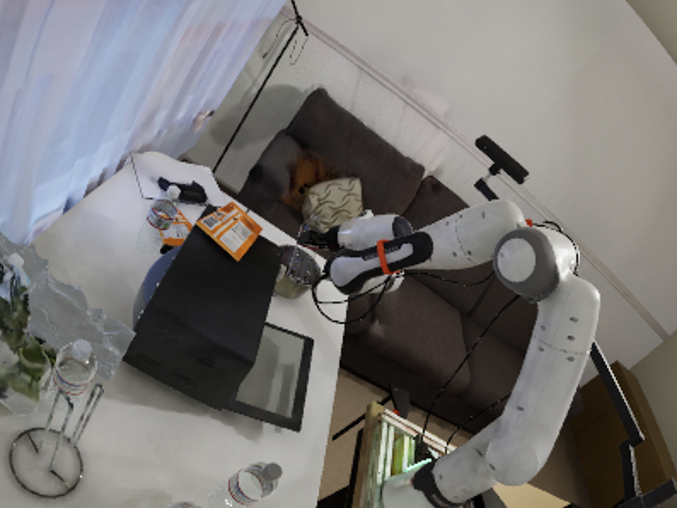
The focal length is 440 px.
nearer the camera, the orange snack bag at pixel x=229, y=234 or the black toaster oven at pixel x=203, y=323 = the black toaster oven
the spot at pixel x=253, y=251/the spot at pixel x=338, y=382 farther from lens = the spot at pixel x=338, y=382
depth of the spot at pixel x=338, y=268 = 36.5 inches
the spot at pixel x=116, y=421 distance from viewpoint = 26.7 inches
the spot at pixel x=86, y=454 camera distance = 23.6 inches
the spot at pixel x=340, y=307 z-depth = 53.1 inches
the spot at pixel x=364, y=464 camera depth = 38.0 inches
Euclidean the black toaster oven at pixel x=203, y=323–the orange snack bag at pixel x=229, y=234 = 9.2 inches
